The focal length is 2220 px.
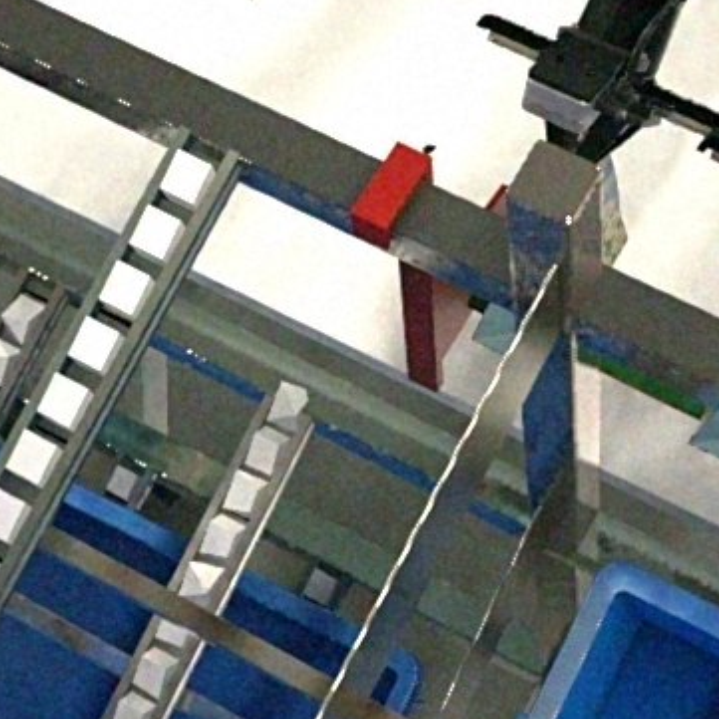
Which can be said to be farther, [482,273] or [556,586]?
[556,586]

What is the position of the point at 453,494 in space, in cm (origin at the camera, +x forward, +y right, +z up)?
(120.6, 5.1, -7.3)

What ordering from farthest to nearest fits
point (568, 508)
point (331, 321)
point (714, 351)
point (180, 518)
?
point (180, 518) > point (331, 321) > point (568, 508) > point (714, 351)

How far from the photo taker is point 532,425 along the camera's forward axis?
1.426m

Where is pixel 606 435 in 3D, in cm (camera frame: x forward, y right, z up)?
(158.3, 17.6, -5.4)

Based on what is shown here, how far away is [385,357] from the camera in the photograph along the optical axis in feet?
5.320

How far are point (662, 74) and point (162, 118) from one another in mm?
522

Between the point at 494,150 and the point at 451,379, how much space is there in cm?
19.1

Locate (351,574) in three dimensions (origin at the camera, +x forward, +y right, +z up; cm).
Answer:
(205.6, -0.7, -19.9)

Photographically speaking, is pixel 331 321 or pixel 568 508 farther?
pixel 331 321

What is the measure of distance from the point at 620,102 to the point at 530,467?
309mm

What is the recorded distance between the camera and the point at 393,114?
67.02 inches

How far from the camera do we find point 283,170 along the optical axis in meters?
1.296

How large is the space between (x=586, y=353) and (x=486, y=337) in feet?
0.634

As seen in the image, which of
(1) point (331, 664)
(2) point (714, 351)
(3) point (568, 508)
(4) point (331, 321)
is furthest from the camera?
(1) point (331, 664)

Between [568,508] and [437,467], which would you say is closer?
[568,508]

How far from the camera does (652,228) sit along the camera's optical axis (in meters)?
1.646

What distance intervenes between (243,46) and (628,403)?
422 millimetres

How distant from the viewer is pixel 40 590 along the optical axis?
2097 mm

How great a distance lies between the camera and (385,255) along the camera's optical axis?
1.655 metres

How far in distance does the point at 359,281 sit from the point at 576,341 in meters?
0.399

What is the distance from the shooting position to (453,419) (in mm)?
2420

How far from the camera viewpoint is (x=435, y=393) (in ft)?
5.311
